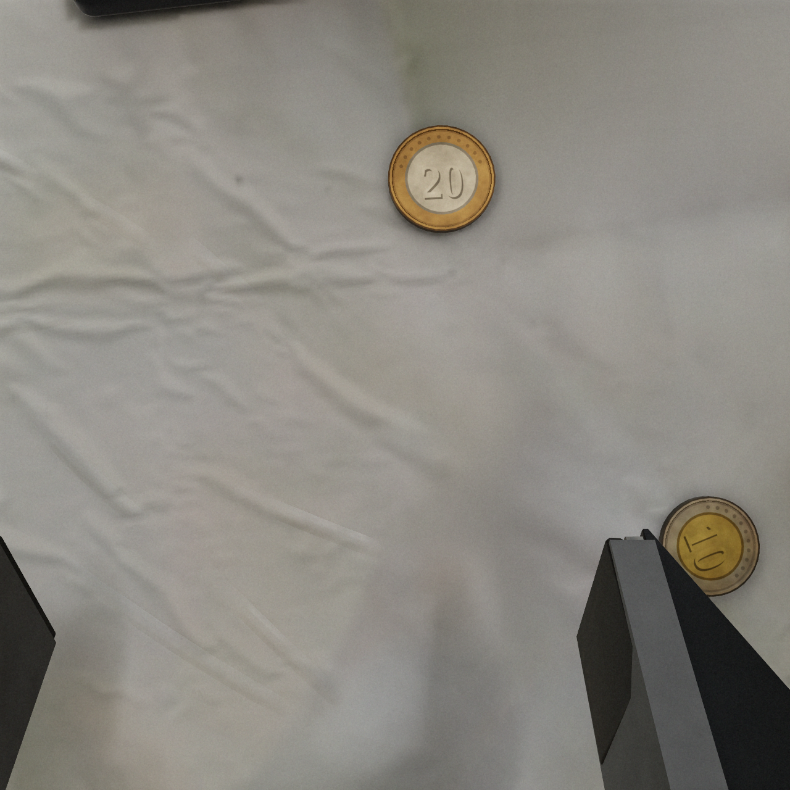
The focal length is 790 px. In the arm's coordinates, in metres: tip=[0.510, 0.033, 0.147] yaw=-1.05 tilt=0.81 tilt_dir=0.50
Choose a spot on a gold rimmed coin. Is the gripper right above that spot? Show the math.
Gold rimmed coin: at (441, 158)
Going straight down, the gripper lands at: (343, 489)
Gap right in the picture: about 0.027 m
Gap up in the picture: about 0.091 m
Picture right, in the arm's axes = (cos(yaw), sin(yaw)) = (cos(-1.05), sin(-1.05)) = (0.498, -0.867)
Picture up, in the arm's axes = (-sin(yaw), cos(yaw)) = (0.867, 0.498)
Move = gap right * picture right + gap up * picture up = 0.027 * (0.498, -0.867) + 0.091 * (0.867, 0.498) = (0.092, 0.022) m
Goal = tip + move = (0.510, 0.033) + (0.092, 0.022) = (0.602, 0.055) m
Distance to move = sqrt(0.092^2 + 0.022^2) = 0.095 m
Lined up (within 0.02 m)? 0.095 >= 0.02, so no
